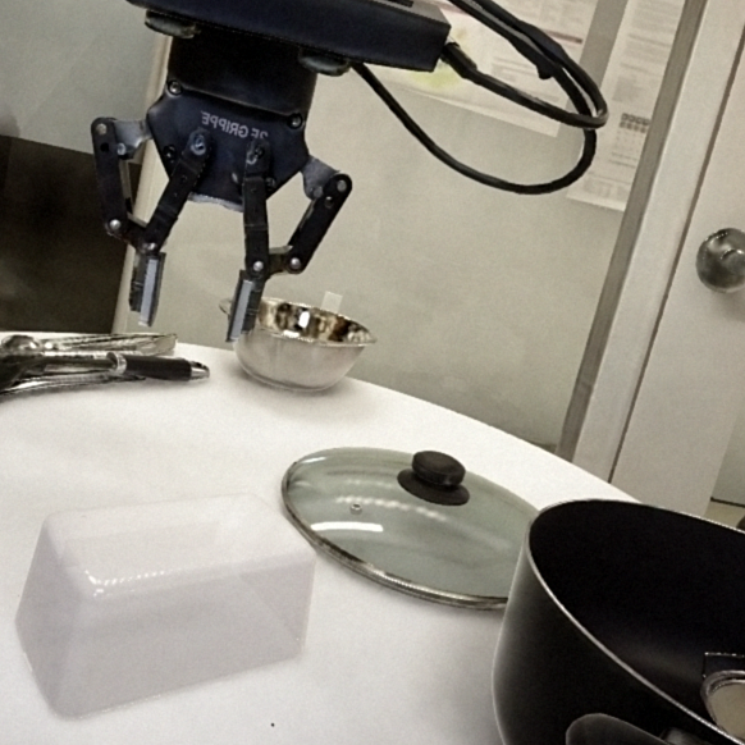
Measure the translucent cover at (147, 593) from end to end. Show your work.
Actual size: about 15.6 cm
Endpoints: (16, 629), (312, 548)
Apparent size = sqrt((312 - 16)^2 + (629 - 548)^2) = 307 px
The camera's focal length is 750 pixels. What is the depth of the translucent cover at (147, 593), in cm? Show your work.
Distance = focal length * actual size / apparent size = 750 * 15.6 / 307 = 38.1 cm
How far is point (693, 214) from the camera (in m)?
1.106
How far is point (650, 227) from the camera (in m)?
1.109
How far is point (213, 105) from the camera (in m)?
0.373
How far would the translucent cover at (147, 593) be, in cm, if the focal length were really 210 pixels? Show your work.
Distance = focal length * actual size / apparent size = 210 * 15.6 / 307 = 10.7 cm
